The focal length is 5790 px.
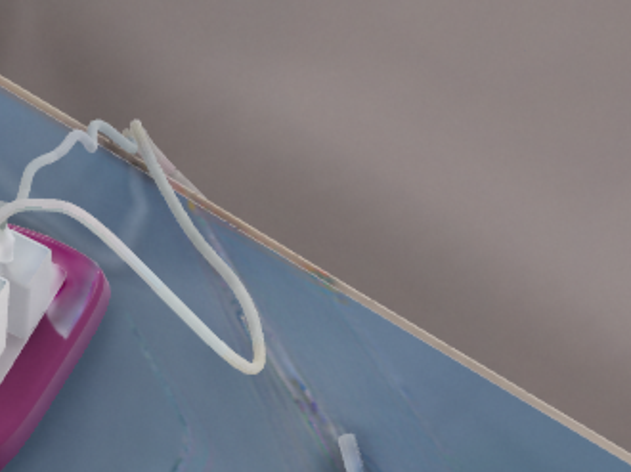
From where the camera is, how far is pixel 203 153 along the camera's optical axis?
129.13 inches

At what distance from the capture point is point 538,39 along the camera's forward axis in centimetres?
333.3

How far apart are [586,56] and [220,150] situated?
221mm

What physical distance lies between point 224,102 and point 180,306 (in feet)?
3.388

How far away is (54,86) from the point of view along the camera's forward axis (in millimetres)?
3294

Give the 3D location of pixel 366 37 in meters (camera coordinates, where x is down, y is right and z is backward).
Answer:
(-0.114, 0.029, -3.325)

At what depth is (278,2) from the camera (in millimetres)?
3331

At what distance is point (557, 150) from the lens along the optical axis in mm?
3299

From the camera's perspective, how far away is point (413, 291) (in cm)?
324.8

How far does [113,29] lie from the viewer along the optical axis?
10.875 ft

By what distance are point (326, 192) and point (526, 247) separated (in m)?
0.118

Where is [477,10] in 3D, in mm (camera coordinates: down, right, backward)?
(-130, 93, -3339)

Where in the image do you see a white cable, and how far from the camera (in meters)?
(169,297), 2.269 meters

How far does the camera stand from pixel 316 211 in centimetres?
326.8

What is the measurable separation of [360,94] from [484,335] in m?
0.167
